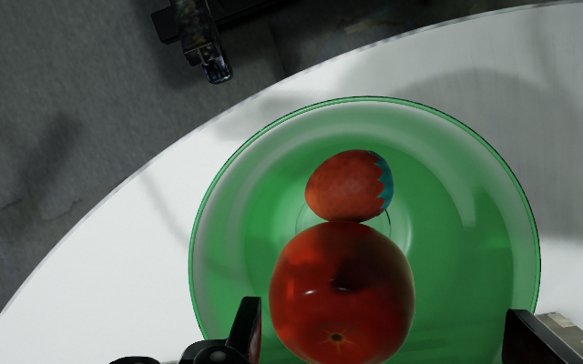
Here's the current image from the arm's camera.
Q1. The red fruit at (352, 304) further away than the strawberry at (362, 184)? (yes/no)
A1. No.

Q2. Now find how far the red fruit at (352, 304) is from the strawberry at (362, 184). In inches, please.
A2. 2.4

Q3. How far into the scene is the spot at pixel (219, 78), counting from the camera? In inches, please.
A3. 11.3

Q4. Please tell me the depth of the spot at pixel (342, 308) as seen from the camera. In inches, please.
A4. 7.6

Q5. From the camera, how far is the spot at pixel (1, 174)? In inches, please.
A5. 40.4

